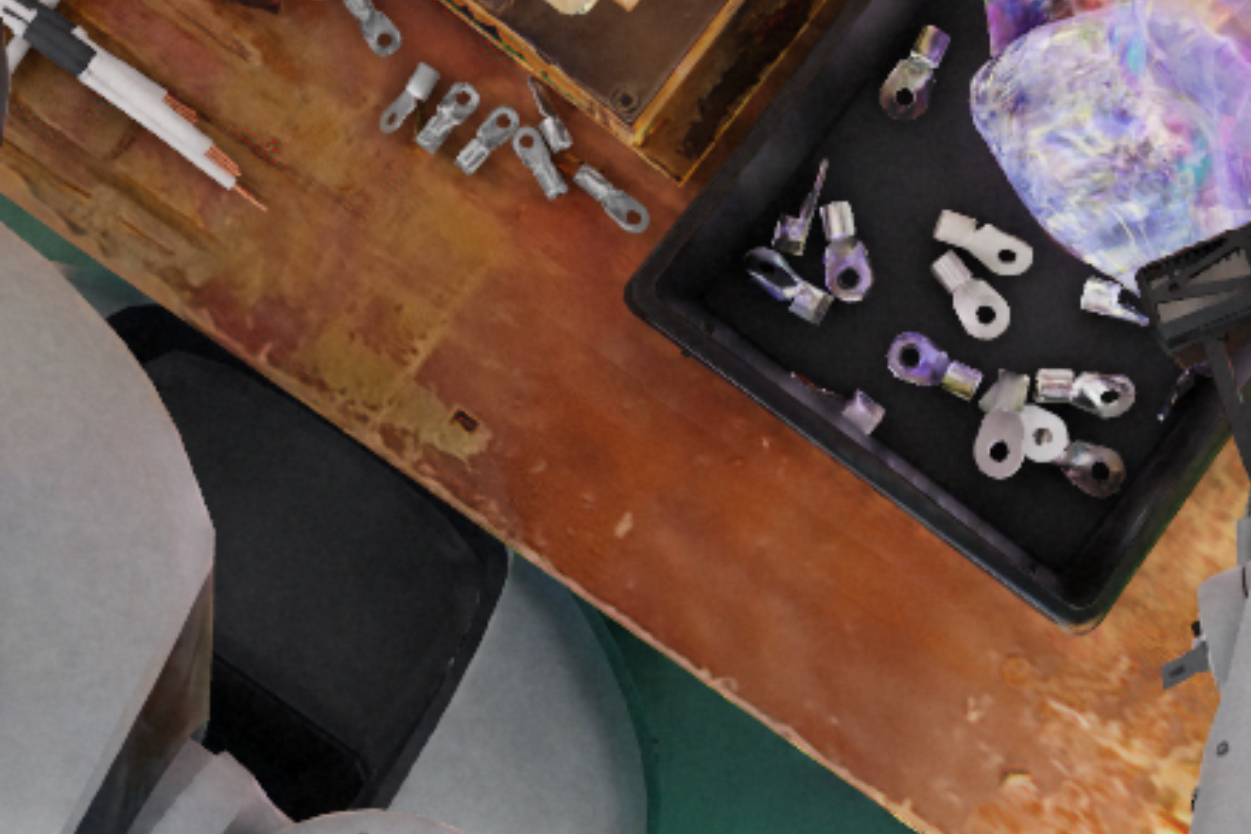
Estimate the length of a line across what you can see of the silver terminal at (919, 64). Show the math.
Real size ≈ 4.4 cm
Opposite edges: (893, 118), (938, 28)
Size in the image = √((938 − 893)² + (118 − 28)²) = 101 px
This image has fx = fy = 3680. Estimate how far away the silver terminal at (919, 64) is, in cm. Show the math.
Distance = focal length × real size ÷ size in the image = 3680 × 4.4 ÷ 101 = 160.3 cm
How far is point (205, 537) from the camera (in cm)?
108.1
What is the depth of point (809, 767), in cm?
232.9
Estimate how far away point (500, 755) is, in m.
1.98
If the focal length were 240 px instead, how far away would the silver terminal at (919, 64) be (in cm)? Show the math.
Distance = focal length × real size ÷ size in the image = 240 × 4.4 ÷ 101 = 10.5 cm
